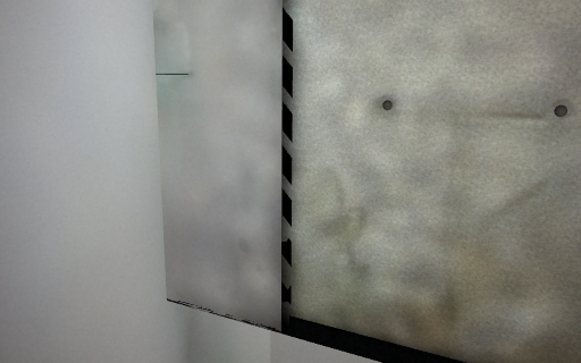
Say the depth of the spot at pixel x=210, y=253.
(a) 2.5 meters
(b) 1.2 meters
a
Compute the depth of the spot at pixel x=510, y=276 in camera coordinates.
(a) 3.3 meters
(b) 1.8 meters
b
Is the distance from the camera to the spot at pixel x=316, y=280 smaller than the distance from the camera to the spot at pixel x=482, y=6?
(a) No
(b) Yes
a
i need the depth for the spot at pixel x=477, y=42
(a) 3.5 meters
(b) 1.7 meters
b
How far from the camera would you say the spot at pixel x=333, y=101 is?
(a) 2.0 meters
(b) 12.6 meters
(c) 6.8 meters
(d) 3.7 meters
a
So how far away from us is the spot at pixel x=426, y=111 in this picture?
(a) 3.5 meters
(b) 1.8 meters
b
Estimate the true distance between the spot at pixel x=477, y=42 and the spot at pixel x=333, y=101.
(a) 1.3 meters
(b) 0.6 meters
b
